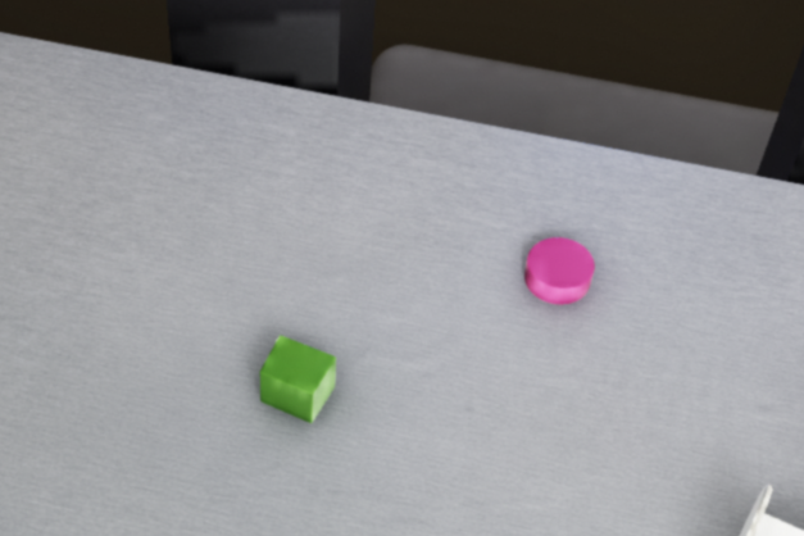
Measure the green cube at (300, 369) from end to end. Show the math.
Physical span ≈ 3.5 cm
Edge pixels: (283, 411), (311, 346)
Span in the image = √((311 - 283)² + (411 - 346)²) = 71 px
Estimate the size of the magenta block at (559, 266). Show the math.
Physical span ≈ 3.7 cm
Edge pixels: (550, 303), (567, 238)
Span in the image = √((567 - 550)² + (303 - 238)²) = 67 px
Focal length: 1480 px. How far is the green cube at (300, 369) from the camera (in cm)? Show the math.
Distance from the camera = focal length · physical span / span in the image = 1480 · 3.5 / 71 = 73.0 cm
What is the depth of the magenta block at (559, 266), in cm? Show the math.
Distance from the camera = focal length · physical span / span in the image = 1480 · 3.7 / 67 = 81.7 cm
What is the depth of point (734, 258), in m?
0.789
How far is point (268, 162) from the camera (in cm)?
82.5
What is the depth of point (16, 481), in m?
0.700
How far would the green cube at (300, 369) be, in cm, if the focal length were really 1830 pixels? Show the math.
Distance from the camera = focal length · physical span / span in the image = 1830 · 3.5 / 71 = 90.2 cm
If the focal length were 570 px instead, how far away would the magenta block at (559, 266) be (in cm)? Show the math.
Distance from the camera = focal length · physical span / span in the image = 570 · 3.7 / 67 = 31.5 cm
